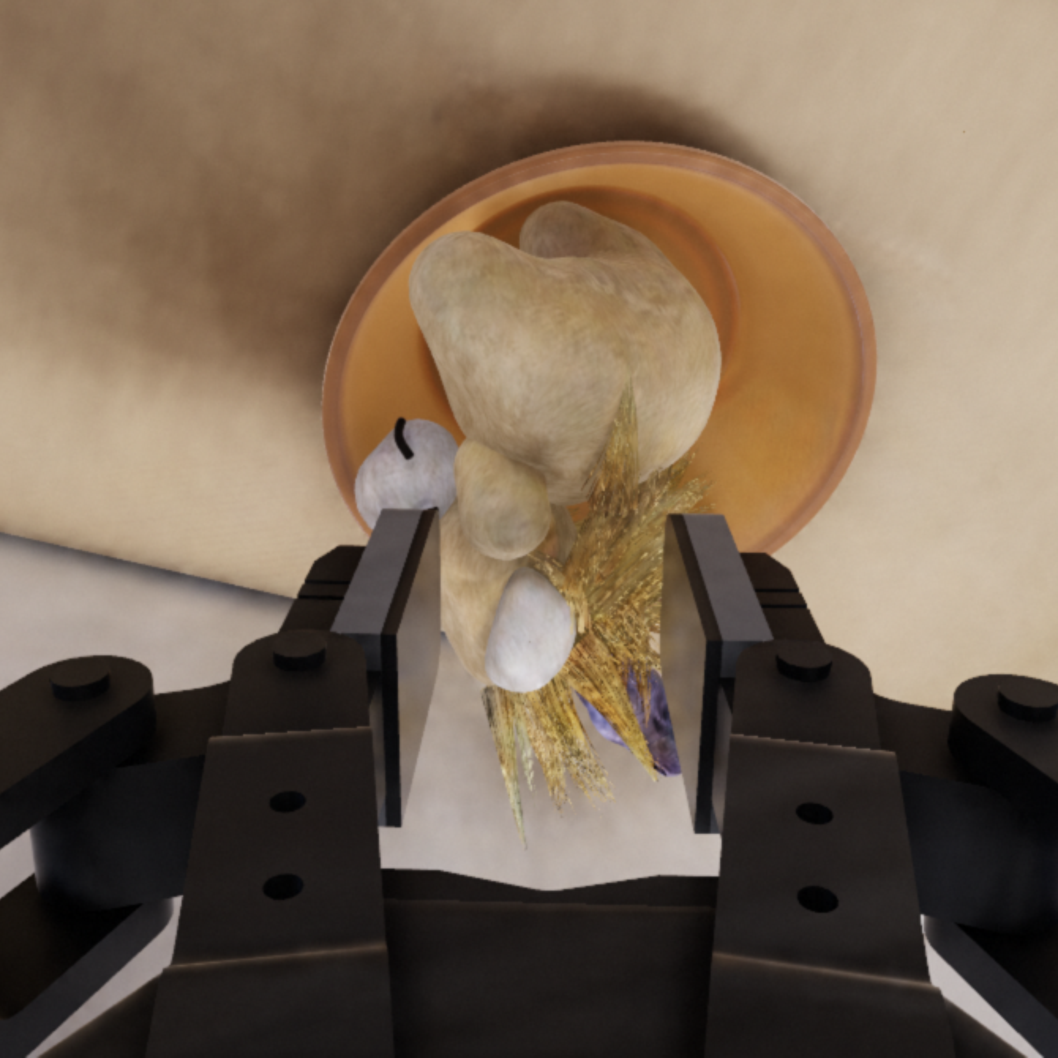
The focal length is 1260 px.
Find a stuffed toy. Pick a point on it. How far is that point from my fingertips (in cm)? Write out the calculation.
Where the fingertips would meet: at (550, 603), depth ≈ 15.4 cm
Stuffed toy: at (615, 343), depth ≈ 15.1 cm
Forward = object depth - fingertip depth = 15.1 - 15.4 = -0.3 cm
Right of the fingertips ≈ 0.8 cm
Down from the fingertips ≈ -3.2 cm
Distance = sqrt(forward^2 + right^2 + down^2) = sqrt((-0.3)^2 + 0.8^2 + (-3.2)^2) = 3.3 cm
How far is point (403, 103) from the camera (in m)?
0.180
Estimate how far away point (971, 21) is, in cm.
18.0
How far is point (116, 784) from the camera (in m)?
0.107
